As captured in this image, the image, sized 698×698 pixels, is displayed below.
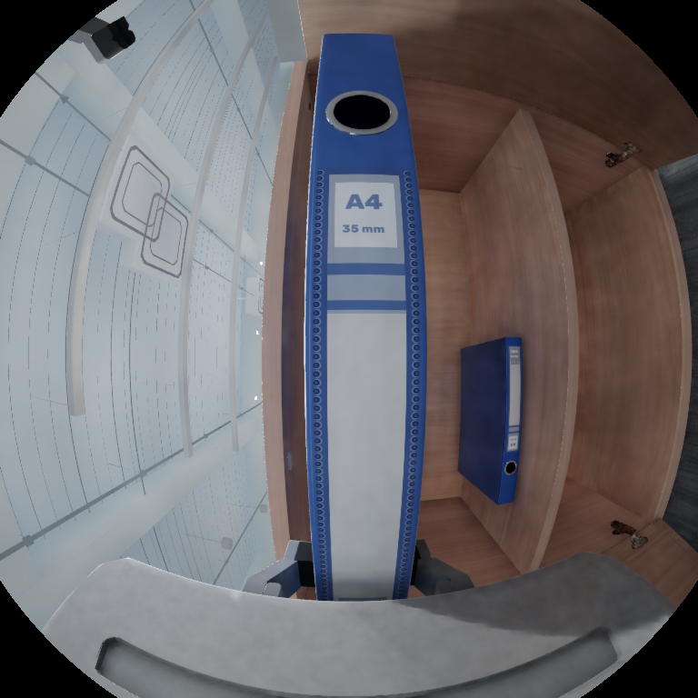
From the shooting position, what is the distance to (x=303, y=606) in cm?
6.4

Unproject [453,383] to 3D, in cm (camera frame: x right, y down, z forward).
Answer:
(27.0, 9.0, 70.5)

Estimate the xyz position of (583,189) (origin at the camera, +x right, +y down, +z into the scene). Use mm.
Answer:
(660, -450, 535)

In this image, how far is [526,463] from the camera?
420 millimetres

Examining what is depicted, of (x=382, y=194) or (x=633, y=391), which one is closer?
(x=382, y=194)

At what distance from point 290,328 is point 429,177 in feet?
1.957

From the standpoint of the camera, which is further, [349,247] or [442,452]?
[442,452]

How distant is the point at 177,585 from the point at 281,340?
25.0 centimetres

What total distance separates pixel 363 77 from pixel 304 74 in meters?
0.383

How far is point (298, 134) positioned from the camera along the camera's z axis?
314 millimetres

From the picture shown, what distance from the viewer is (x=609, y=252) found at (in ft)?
1.761

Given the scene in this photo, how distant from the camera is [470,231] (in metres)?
0.670

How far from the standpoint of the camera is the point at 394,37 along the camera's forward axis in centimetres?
23.2

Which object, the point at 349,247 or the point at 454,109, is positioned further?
the point at 454,109

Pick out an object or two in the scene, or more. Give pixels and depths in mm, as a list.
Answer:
- blue folder [497, 434]: 476 mm

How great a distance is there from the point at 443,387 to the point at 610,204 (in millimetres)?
726

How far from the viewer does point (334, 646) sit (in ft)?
0.159

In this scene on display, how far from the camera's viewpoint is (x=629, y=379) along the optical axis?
48.9 centimetres
